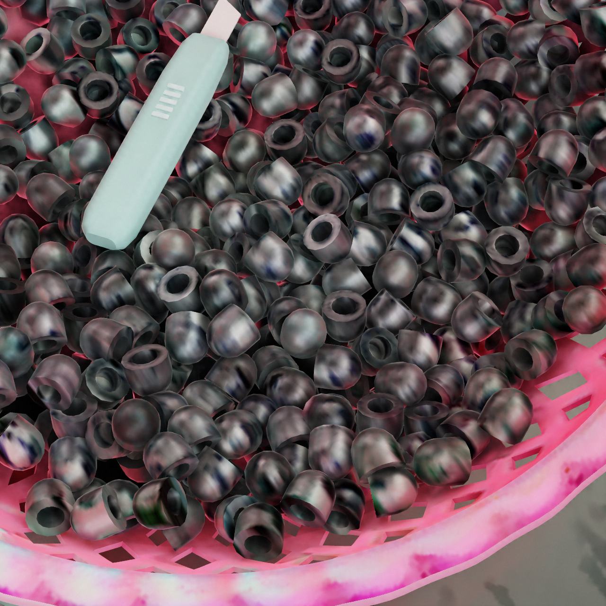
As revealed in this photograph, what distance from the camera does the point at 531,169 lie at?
45.1 cm

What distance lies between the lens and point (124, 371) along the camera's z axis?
0.399 m

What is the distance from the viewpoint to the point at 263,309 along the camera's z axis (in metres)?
0.420

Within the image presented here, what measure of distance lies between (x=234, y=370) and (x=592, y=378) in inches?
3.97

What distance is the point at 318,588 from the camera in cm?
33.9

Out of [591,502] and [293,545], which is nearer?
[293,545]

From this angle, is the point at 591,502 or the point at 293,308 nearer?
the point at 293,308

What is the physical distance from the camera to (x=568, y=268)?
0.419 metres

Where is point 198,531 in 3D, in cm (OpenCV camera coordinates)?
(-2.8, 6.2, 38.3)

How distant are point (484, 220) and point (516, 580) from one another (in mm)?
114

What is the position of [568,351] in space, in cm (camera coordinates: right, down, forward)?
(7.8, 1.4, 41.6)

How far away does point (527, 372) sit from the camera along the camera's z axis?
0.409m

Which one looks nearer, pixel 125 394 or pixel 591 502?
pixel 125 394

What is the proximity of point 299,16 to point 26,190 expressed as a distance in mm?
115

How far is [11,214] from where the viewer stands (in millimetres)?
468

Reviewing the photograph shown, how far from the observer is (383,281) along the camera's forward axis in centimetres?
42.7

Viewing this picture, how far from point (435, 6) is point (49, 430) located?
0.646ft
